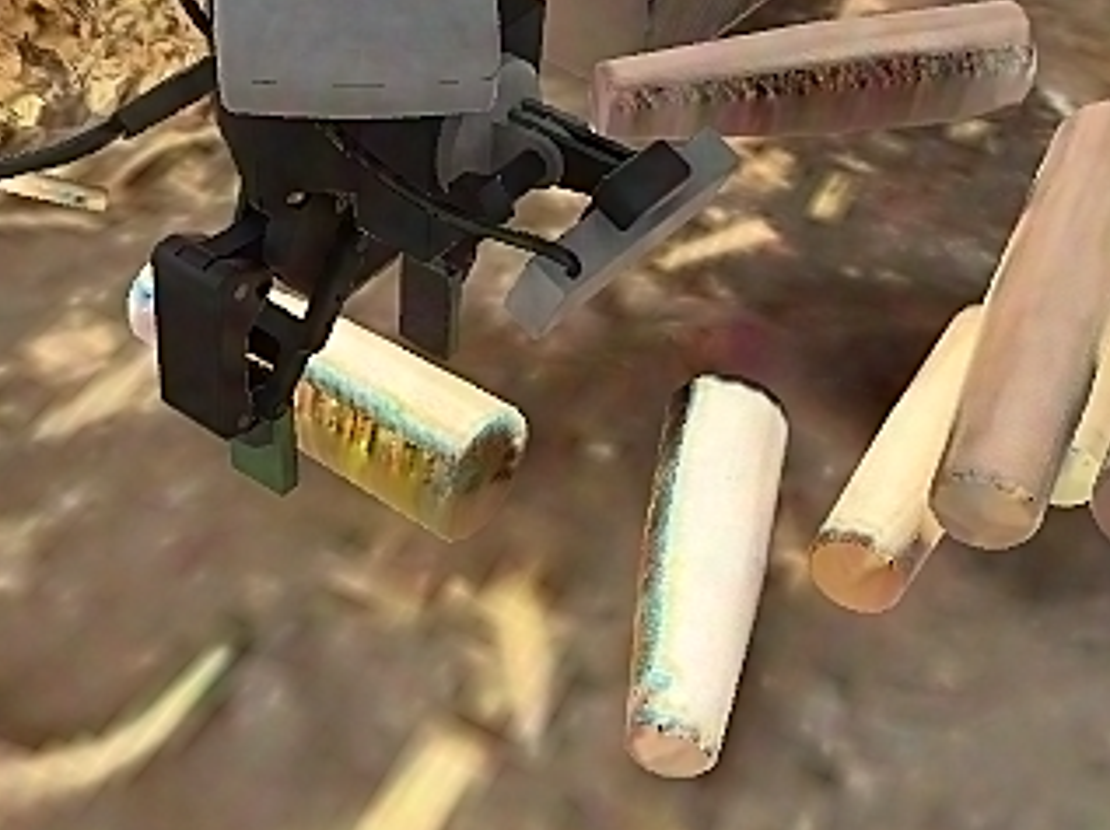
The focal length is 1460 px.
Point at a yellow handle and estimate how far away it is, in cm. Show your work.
Pixel: (365, 422)
Edge pixels: (371, 493), (440, 369)
Span in the image = sqrt((440 - 371)**2 + (493 - 369)**2) = 142 px
Real span ~ 4.7 cm
Distance = focal length * real span / span in the image = 1460 * 4.7 / 142 = 48.3 cm
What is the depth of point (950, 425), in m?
0.489
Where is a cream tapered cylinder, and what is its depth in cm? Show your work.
Pixel: (709, 474)
Edge pixels: (641, 565), (763, 586)
Span in the image = sqrt((763 - 641)**2 + (586 - 565)**2) = 124 px
Real span ~ 3.9 cm
Distance = focal length * real span / span in the image = 1460 * 3.9 / 124 = 45.9 cm
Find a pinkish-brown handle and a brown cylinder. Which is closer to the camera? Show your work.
Pinkish-brown handle: pixel (730, 78), depth ~ 63.5 cm
Brown cylinder: pixel (1052, 302), depth ~ 49.4 cm
Compare the depths: 49.4 < 63.5
Closer to the camera: brown cylinder
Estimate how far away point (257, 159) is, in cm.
40.8
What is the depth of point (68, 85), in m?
0.634
